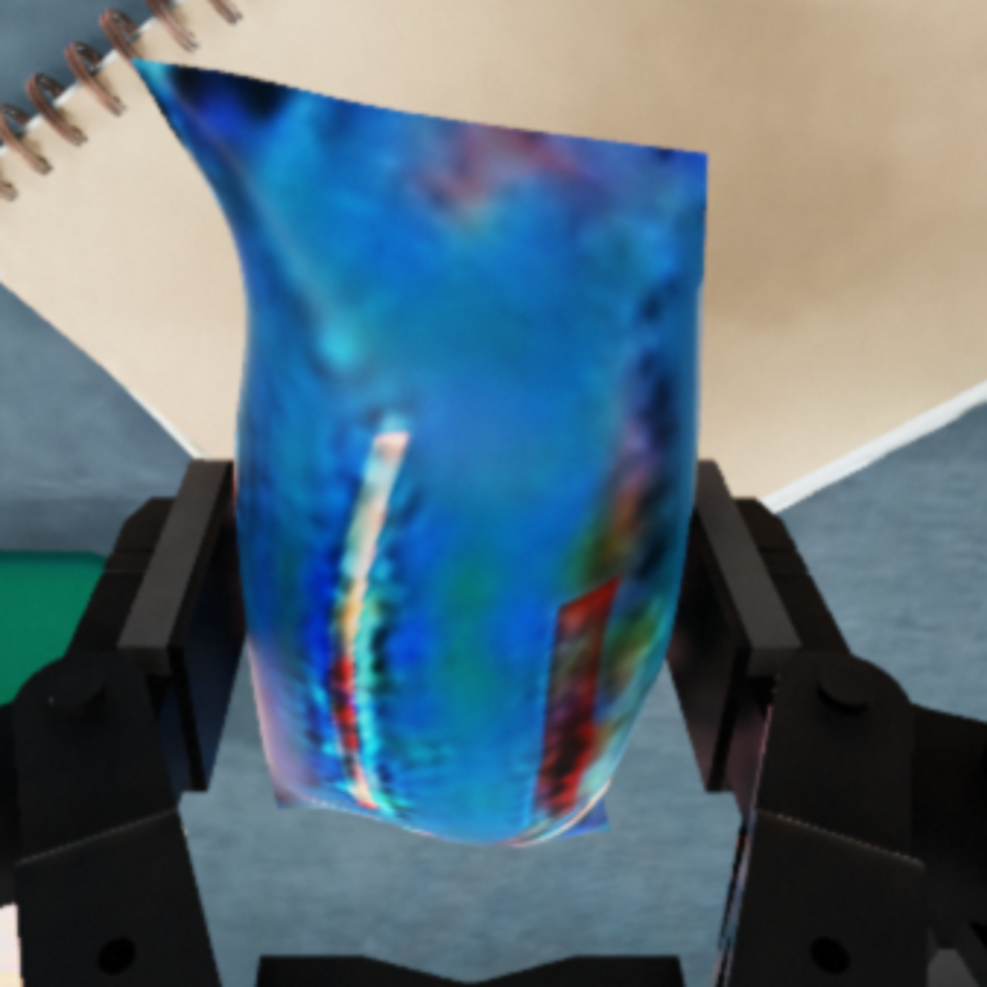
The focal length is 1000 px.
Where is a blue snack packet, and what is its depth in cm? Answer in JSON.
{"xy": [538, 445], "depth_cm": 10.4}
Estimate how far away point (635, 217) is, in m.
0.103
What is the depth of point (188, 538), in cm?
11.5
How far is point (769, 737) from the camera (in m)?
0.089
